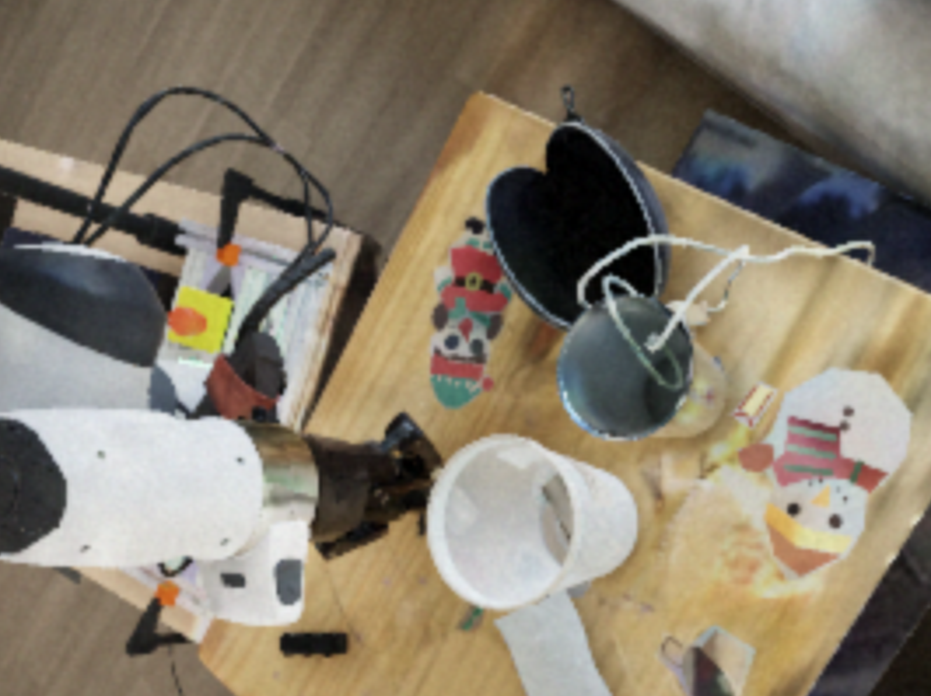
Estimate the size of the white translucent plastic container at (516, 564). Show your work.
Physical size ≈ 15.5 cm
Edge pixels: (427, 524), (636, 524)
Size in the image = 636 - 427 = 209 px
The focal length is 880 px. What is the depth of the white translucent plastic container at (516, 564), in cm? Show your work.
Distance from the camera = focal length × physical size / size in the image = 880 × 15.5 / 209 = 65.3 cm
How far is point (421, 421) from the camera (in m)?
0.772
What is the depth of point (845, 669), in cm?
111.1
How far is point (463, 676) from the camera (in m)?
0.734
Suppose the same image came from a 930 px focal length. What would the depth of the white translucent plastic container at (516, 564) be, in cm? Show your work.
Distance from the camera = focal length × physical size / size in the image = 930 × 15.5 / 209 = 69.0 cm
